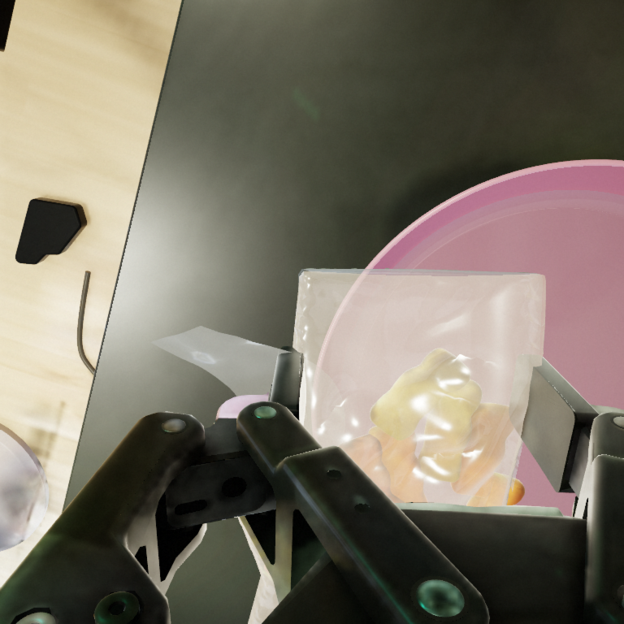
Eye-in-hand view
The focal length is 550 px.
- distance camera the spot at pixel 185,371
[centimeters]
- It's about 23.5cm away.
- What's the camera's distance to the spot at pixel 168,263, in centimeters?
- 22.0cm, roughly.
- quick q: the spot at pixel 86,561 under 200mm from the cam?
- yes
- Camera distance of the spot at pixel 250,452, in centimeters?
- Roughly 11.0cm.
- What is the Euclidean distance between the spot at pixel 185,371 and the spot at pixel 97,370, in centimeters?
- Roughly 3.8cm.
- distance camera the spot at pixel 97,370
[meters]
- Approximately 0.236m.
